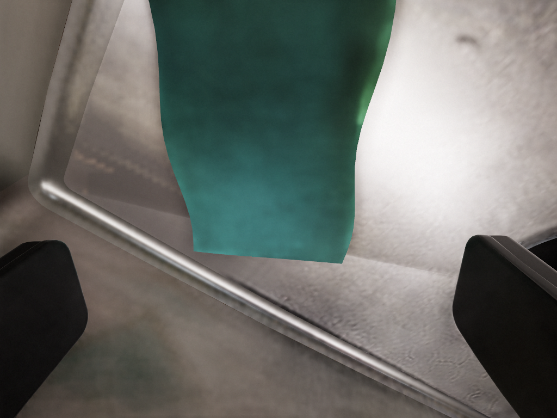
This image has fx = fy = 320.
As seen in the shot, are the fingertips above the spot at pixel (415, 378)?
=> Yes.
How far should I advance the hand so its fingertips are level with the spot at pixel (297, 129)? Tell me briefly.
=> Around 4.8 cm forward.
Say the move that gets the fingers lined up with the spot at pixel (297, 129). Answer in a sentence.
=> Move the gripper 0.8 cm to the right and 2.2 cm up.
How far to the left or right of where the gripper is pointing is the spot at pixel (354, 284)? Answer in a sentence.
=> My estimate is 4.3 cm to the right.
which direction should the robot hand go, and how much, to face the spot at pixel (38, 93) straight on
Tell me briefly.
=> About 8.4 cm to the left and 3.3 cm up.
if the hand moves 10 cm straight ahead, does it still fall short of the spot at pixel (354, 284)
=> No.
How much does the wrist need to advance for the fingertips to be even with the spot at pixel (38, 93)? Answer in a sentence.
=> It's 5.4 cm.
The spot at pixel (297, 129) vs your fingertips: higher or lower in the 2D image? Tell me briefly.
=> The spot at pixel (297, 129) is higher in the 2D image.
